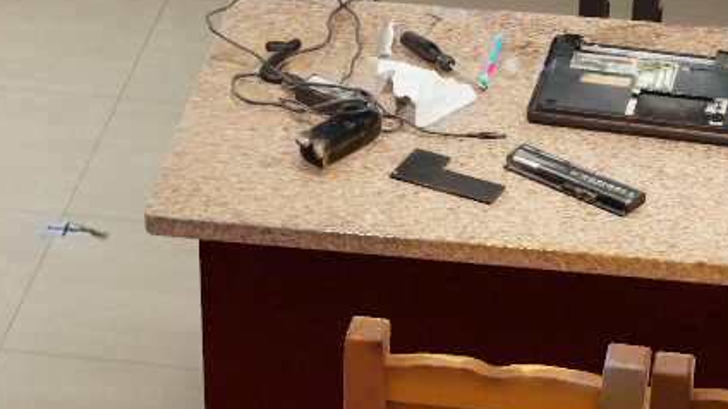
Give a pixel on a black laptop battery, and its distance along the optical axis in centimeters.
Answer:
[588,181], 416.9 centimeters

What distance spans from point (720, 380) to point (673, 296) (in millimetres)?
159

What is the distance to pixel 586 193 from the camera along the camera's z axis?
163.55 inches

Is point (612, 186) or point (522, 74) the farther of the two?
point (522, 74)

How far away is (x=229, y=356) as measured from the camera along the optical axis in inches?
177.62

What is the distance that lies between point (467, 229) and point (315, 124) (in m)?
0.357

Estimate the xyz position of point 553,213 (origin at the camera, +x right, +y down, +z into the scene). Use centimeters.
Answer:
(26.4, 1.3, 413.5)

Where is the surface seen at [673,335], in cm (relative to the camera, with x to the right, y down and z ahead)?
(45.3, 19.2, 435.5)

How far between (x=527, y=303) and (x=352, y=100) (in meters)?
0.394

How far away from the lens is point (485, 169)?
4236 millimetres

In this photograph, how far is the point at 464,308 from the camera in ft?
14.409

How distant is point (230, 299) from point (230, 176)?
29.8 centimetres

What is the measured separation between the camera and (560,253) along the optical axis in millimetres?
4057

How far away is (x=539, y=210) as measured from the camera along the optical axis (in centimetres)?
414.2

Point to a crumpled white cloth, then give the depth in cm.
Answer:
[445,95], 437.0 cm

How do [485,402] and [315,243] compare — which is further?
[315,243]

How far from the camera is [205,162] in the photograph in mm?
4253

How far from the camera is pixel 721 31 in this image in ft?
15.022

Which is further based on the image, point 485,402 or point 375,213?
point 375,213

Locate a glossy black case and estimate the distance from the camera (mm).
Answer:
(325, 140), 4216 mm
